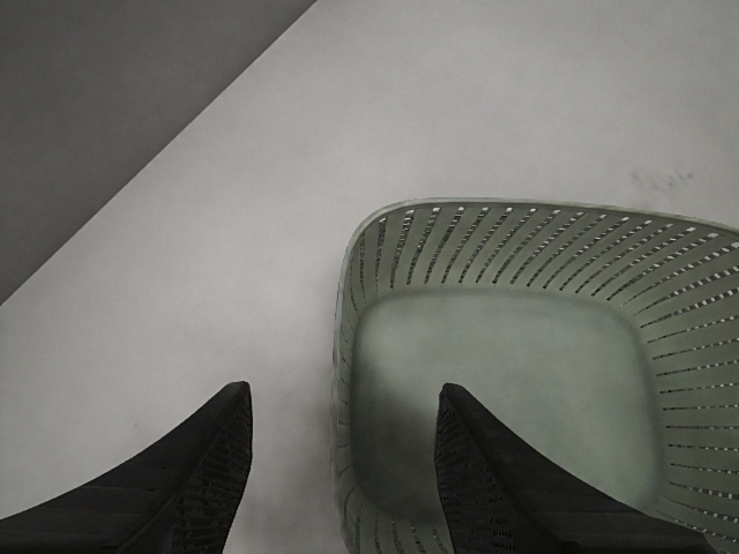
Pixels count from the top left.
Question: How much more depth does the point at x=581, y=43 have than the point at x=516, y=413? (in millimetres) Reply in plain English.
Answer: 110 millimetres.

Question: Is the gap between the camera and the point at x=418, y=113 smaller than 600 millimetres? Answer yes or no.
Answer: yes

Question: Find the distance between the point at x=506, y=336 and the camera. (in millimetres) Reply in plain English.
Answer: Estimated at 283 millimetres.

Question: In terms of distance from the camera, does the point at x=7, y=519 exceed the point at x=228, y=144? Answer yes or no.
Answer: no

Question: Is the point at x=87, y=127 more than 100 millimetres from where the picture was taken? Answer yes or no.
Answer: yes

